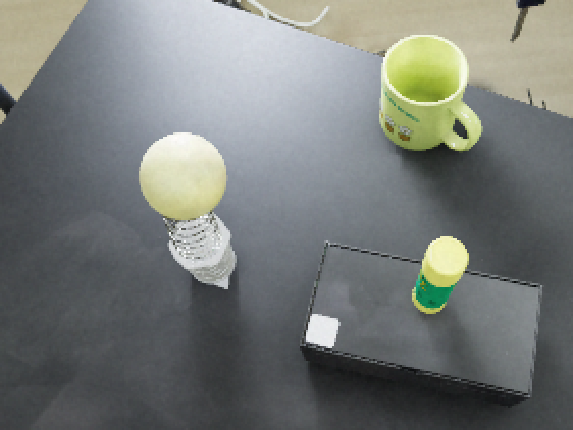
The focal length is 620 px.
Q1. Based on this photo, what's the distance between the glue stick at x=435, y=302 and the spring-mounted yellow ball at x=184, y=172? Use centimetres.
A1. 23.2

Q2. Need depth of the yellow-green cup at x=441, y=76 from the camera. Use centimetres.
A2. 68.1

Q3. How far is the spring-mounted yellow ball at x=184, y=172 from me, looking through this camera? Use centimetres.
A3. 50.5

